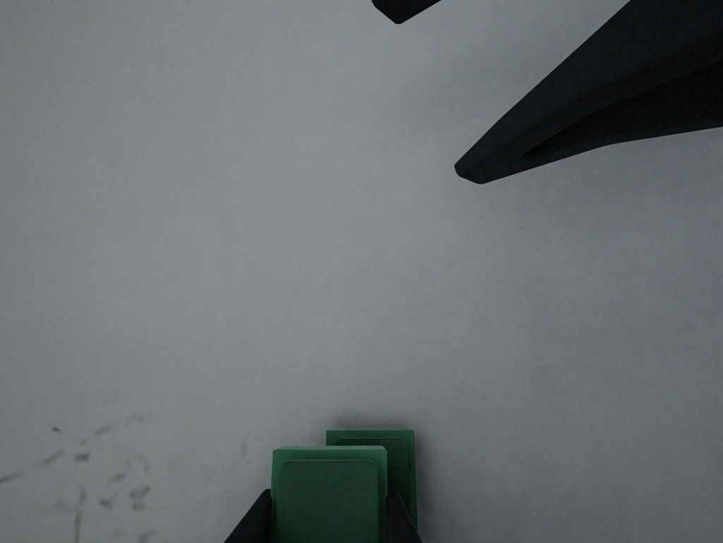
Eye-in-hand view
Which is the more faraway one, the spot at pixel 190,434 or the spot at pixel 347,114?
the spot at pixel 347,114

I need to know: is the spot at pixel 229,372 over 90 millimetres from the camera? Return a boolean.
true

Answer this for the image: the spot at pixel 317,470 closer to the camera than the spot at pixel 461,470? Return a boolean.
true

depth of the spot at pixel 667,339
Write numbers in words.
one hundred ninety millimetres

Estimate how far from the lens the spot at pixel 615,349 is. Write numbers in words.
one hundred eighty-eight millimetres

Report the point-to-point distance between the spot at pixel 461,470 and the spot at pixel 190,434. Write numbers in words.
one hundred eight millimetres

